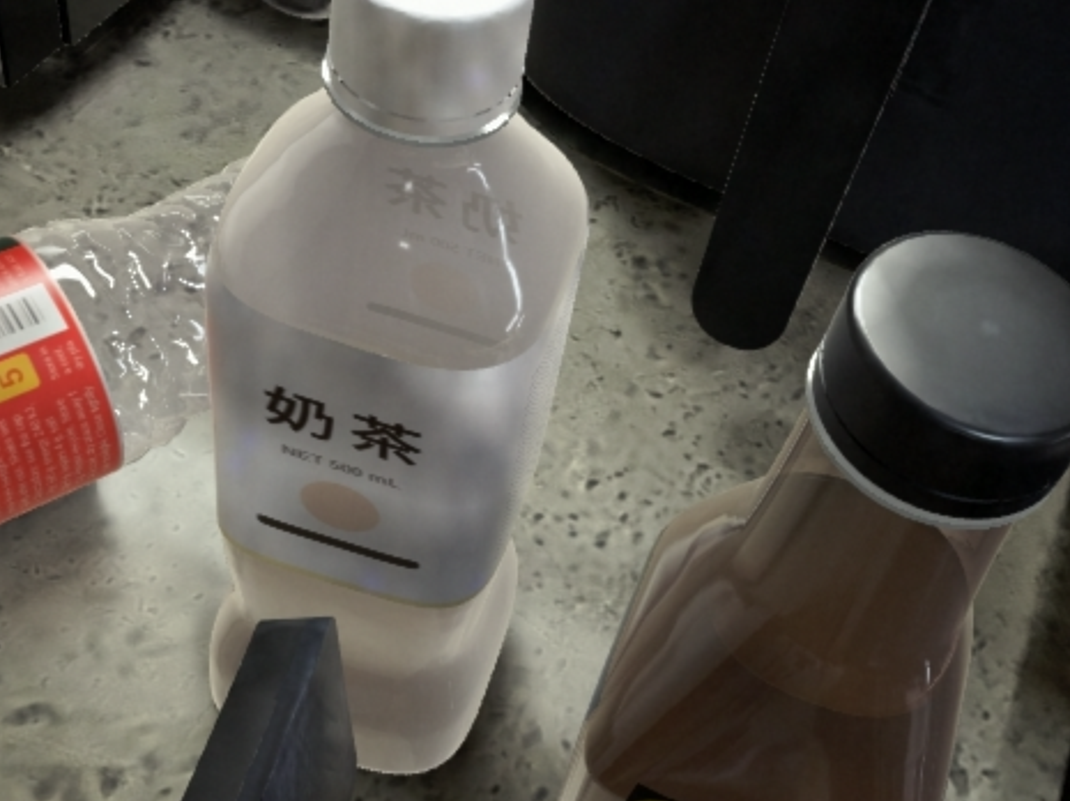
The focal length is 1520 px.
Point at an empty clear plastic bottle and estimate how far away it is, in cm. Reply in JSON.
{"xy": [65, 383], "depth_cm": 35.4}
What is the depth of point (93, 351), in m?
0.357
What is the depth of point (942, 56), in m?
0.437
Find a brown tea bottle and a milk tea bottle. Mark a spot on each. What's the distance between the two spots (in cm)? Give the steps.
Brown tea bottle: pixel (788, 675), depth: about 23.6 cm
Milk tea bottle: pixel (390, 500), depth: about 28.1 cm
Gap across the image: about 7.5 cm
Depth gap = 28.1 - 23.6 = 4.5 cm
Straight-line distance = sqrt(gap across the image^2 + depth gap^2) = sqrt(7.5^2 + 4.5^2) = 8.7 cm
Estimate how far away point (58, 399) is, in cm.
35.3
